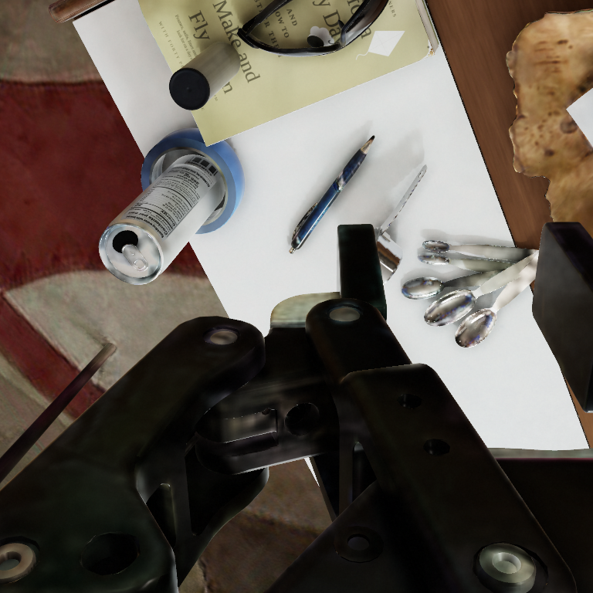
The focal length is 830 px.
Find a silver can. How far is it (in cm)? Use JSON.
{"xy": [146, 257], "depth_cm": 64.9}
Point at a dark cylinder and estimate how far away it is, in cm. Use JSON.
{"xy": [227, 61], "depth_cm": 64.6}
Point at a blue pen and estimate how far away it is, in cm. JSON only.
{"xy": [354, 167], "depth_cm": 71.9}
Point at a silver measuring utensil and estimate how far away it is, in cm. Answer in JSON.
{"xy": [387, 252], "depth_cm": 72.2}
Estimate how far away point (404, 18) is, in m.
0.623
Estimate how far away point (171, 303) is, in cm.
136.4
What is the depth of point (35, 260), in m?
1.392
